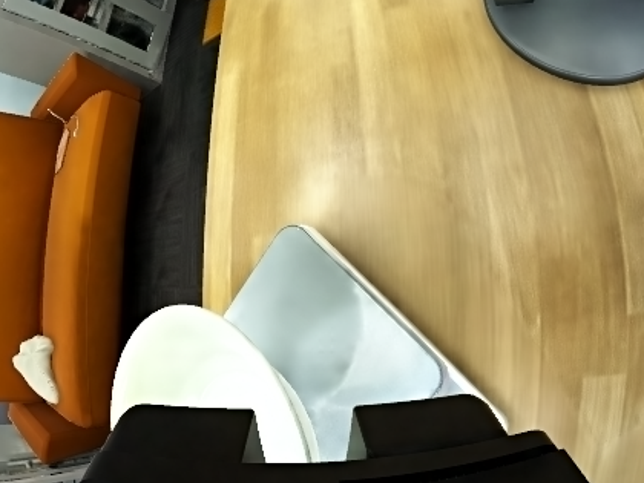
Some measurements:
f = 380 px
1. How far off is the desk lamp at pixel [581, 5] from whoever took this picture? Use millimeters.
The desk lamp at pixel [581, 5] has a depth from the camera of 174 millimeters.
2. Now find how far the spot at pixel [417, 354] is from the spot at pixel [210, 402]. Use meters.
The spot at pixel [210, 402] and the spot at pixel [417, 354] are 0.126 meters apart.
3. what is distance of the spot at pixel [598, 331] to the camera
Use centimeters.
The distance between the lens and the spot at pixel [598, 331] is 16.7 centimeters.
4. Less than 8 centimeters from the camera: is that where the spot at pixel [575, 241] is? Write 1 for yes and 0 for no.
0
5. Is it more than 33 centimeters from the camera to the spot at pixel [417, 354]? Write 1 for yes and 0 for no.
0
